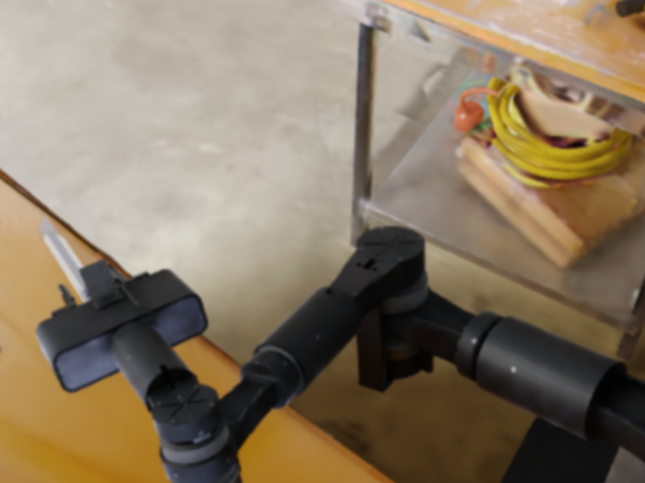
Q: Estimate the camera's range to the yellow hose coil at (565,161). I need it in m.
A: About 2.22 meters from the camera.
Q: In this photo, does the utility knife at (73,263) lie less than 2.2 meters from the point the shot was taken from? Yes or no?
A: Yes
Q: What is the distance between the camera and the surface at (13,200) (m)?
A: Looks like 1.24 meters.
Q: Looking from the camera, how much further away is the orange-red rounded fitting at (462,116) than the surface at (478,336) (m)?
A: Roughly 1.27 meters.
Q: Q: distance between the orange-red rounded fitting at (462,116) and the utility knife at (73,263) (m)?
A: 1.35 meters
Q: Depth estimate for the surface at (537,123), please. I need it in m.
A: Estimated at 2.21 meters.
